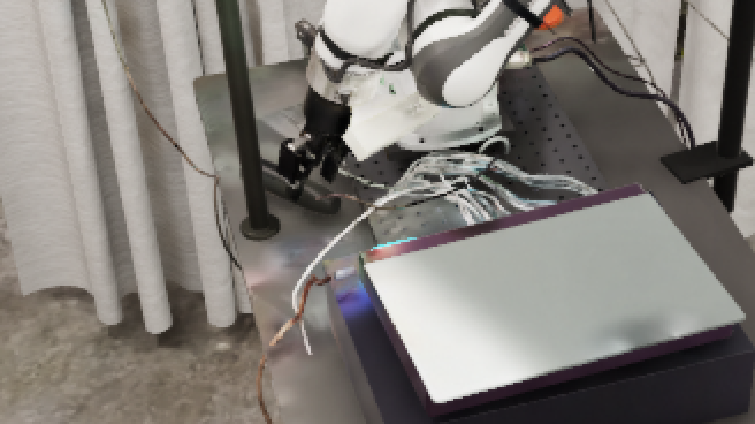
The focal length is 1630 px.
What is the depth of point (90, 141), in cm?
291.9
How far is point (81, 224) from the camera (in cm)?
304.1
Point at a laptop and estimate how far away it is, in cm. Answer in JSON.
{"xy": [443, 298], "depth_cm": 173.4}
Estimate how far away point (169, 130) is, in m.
2.978
